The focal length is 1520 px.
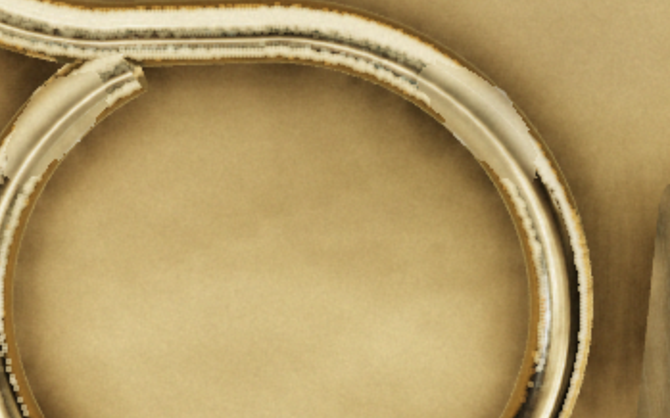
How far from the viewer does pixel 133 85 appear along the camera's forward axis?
0.264 ft

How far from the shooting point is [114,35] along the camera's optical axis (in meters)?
0.079

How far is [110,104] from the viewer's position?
0.081 metres

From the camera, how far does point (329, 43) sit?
0.261 ft

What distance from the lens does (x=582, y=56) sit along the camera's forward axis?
0.274ft

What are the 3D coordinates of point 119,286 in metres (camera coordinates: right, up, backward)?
(-0.012, -0.004, -0.087)

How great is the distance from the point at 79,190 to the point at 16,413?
1.3cm

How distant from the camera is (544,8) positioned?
83 millimetres

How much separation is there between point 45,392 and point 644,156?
3.7 cm

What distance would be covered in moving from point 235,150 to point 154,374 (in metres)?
0.014

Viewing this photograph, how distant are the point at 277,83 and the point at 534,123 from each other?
14 millimetres

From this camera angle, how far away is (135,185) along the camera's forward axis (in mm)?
85

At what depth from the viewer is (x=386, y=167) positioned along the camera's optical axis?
8.5 centimetres

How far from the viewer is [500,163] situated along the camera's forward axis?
82 mm

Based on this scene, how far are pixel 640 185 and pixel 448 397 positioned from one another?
0.054ft

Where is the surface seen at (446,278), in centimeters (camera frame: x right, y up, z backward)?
(0.6, -0.4, -8.7)

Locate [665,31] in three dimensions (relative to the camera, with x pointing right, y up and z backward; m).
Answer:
(0.018, 0.010, -0.083)
